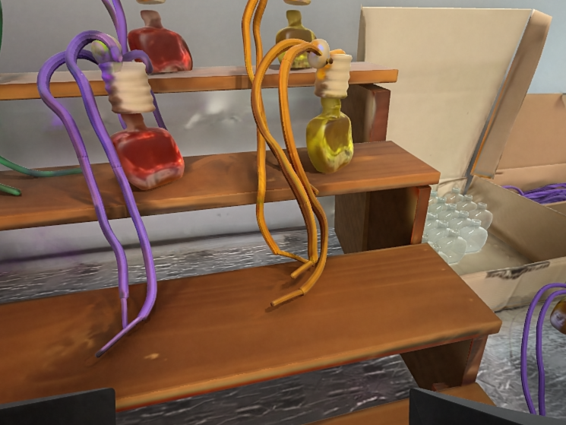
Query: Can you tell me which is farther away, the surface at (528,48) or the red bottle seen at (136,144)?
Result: The surface at (528,48) lies farther out.
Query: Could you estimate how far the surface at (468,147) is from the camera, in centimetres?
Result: Somewhere near 43.2 centimetres.
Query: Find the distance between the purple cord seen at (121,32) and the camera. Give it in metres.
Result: 0.190 metres or so.
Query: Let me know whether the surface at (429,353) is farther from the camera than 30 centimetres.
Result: no
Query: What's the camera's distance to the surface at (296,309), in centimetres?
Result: About 15.9 centimetres.
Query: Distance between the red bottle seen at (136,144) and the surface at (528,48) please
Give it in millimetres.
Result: The distance is about 429 millimetres.
